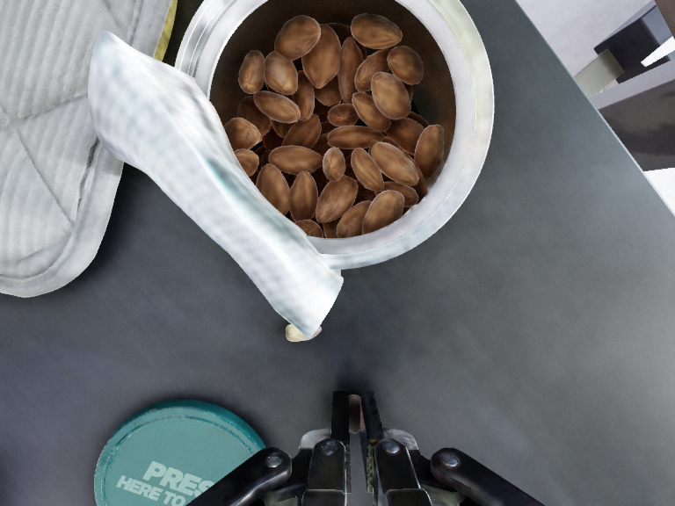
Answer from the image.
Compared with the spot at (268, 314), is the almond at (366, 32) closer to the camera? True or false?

true

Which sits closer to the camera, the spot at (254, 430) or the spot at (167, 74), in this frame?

The spot at (167, 74) is closer.

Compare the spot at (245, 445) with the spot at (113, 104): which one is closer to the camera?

It's the spot at (113, 104).

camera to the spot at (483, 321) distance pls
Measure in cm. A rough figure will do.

16 centimetres.

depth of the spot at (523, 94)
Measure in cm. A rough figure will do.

About 15 centimetres.

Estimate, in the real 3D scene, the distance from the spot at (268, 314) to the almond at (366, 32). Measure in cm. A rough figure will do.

Roughly 12 centimetres in a straight line.

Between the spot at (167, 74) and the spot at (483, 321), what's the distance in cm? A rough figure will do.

Looks like 16 centimetres.

